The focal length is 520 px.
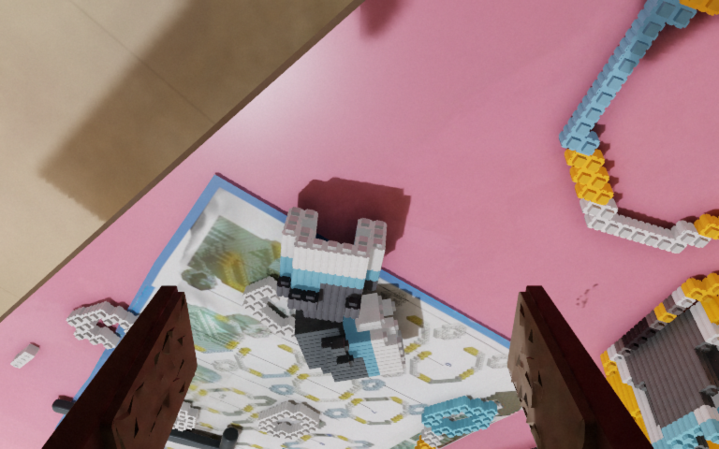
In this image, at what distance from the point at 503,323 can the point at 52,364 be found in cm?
27.8

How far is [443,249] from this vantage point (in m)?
0.226

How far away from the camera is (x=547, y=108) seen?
0.177 m

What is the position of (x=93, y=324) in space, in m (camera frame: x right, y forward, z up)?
(-0.145, 0.282, -0.054)

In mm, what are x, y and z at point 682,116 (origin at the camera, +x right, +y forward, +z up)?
(108, 174, 36)

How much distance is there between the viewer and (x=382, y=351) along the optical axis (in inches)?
9.36

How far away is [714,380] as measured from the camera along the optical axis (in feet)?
0.686

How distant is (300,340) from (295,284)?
1.72 inches

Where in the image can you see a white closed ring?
(287,430)

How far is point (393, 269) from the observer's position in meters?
0.238

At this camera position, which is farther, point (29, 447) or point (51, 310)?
point (29, 447)

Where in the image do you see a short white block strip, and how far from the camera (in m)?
(33, 349), 0.312 m

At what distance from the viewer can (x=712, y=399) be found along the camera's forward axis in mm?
210

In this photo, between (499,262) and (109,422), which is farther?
(499,262)

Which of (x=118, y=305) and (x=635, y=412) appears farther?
(x=118, y=305)

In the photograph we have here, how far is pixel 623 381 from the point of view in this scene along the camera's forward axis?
24.8cm

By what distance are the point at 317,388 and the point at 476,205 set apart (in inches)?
6.52

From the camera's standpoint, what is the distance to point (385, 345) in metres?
0.236

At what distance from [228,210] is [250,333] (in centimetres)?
8.8

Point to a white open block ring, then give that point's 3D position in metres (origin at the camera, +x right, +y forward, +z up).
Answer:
[99, 335], at (-0.144, 0.287, -0.061)
